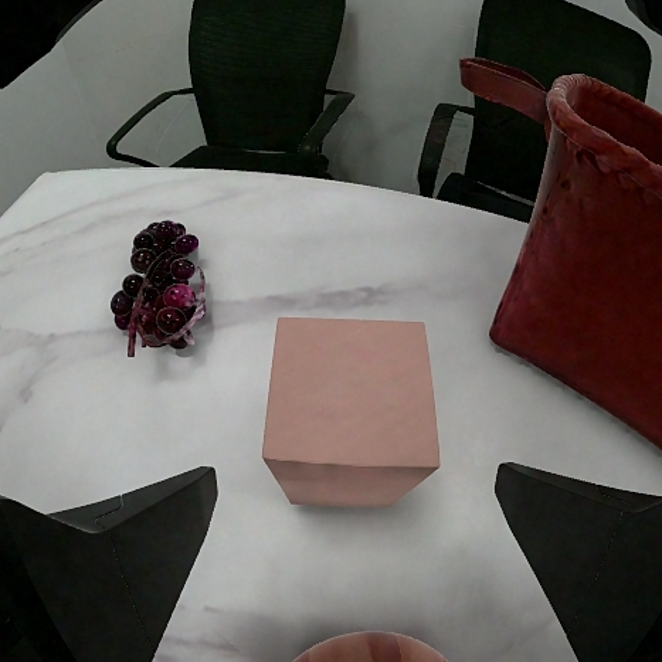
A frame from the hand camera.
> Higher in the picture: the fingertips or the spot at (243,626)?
The fingertips.
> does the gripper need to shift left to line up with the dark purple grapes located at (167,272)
Yes.
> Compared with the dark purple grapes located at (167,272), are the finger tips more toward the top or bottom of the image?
Bottom.
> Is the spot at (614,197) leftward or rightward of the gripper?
right
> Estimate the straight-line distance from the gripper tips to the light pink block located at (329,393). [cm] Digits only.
3.7
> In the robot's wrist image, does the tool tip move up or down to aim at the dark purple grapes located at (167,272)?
up
